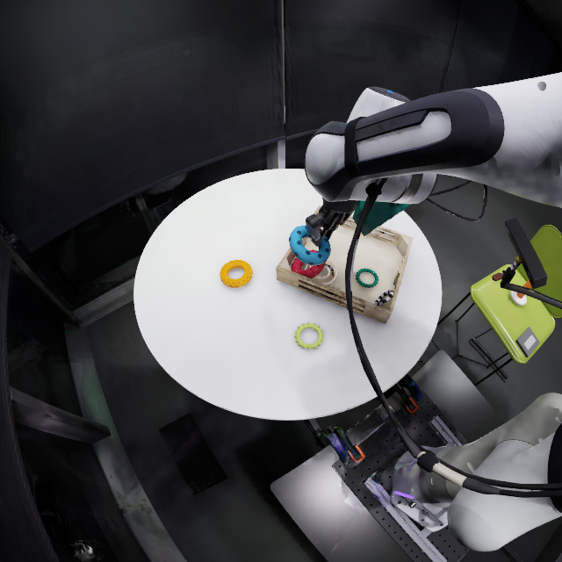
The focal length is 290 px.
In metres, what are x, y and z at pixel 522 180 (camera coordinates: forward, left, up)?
(0.142, -0.171, 0.071)

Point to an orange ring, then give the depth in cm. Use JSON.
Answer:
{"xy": [245, 277], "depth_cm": 72.7}

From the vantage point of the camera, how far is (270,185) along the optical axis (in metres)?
1.007

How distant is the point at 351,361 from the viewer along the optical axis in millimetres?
607

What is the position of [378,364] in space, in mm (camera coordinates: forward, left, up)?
(598, -219, -189)

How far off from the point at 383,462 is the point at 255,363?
1.275 ft

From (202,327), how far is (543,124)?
699 mm

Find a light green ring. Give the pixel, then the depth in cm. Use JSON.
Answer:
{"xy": [310, 326], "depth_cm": 65.3}

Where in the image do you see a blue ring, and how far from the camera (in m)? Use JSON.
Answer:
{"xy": [316, 256], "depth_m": 0.579}

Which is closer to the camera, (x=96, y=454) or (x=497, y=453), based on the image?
(x=497, y=453)

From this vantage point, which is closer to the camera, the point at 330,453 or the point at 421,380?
the point at 330,453

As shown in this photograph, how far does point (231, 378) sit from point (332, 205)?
41.4 cm

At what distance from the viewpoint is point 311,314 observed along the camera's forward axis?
0.683 m

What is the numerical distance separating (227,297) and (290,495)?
513 mm

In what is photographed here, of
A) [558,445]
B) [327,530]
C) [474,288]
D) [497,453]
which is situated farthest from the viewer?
[474,288]

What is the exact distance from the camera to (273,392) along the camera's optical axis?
1.871 feet

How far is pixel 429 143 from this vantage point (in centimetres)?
17.8

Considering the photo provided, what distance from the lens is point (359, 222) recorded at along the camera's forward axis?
0.892ft

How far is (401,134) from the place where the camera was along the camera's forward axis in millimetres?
198

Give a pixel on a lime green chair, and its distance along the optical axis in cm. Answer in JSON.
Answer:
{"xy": [496, 306], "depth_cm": 102.6}

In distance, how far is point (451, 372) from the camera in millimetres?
677
